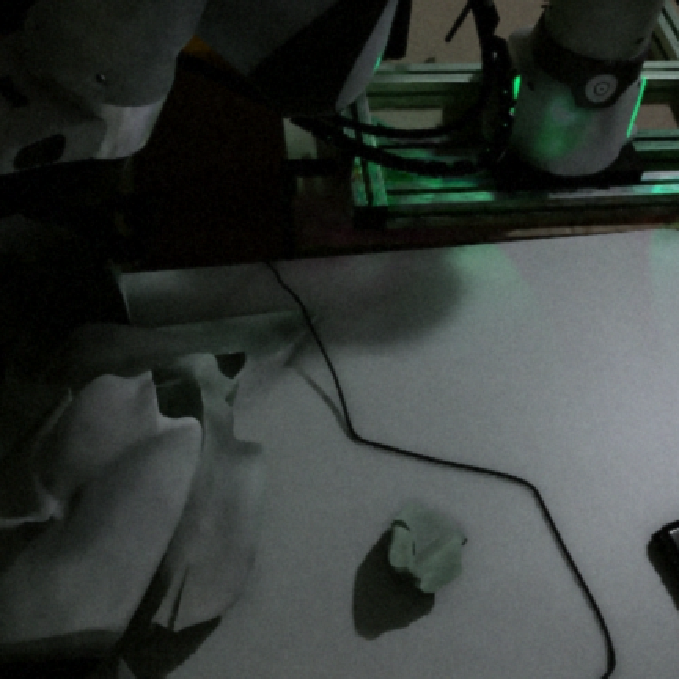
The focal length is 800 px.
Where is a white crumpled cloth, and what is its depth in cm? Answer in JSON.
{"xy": [79, 541], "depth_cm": 47.7}
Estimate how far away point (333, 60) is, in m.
0.480
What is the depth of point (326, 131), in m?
0.579
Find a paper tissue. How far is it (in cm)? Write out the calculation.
Pixel: (429, 554)
Endpoints: (389, 525), (461, 573)
Size in the image = √((461 − 389)² + (573 − 525)²) = 87 px
Physical size ≈ 6.9 cm
Depth = focal length × physical size ÷ size in the image = 800 × 6.9 ÷ 87 = 63.4 cm
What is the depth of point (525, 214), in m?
0.925
